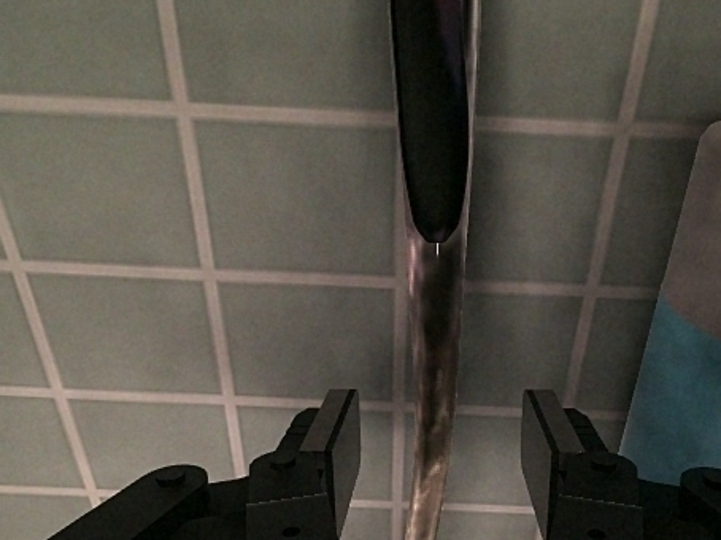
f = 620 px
The lateral move that lines the hand up with the spot at (x=192, y=391) is 0.069m left.
The separation between the fingertips and the spot at (x=636, y=256) measures 0.064m.
Measured sideways from the fingers, the position of the spot at (x=496, y=453) is 0.017m right.
To point straight at the spot at (x=496, y=453), the robot's hand shifts in its camera picture down.
